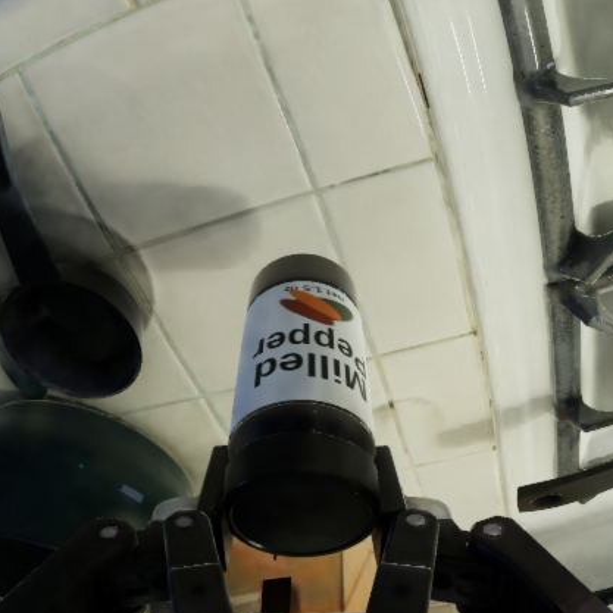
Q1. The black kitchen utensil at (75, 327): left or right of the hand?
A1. Left

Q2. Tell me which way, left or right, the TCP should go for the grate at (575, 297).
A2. Right

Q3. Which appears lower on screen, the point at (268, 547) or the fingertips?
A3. The point at (268, 547)

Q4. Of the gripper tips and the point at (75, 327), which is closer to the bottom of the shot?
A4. The gripper tips

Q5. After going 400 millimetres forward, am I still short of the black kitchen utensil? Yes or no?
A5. No

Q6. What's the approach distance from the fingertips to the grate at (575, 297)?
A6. 132 millimetres

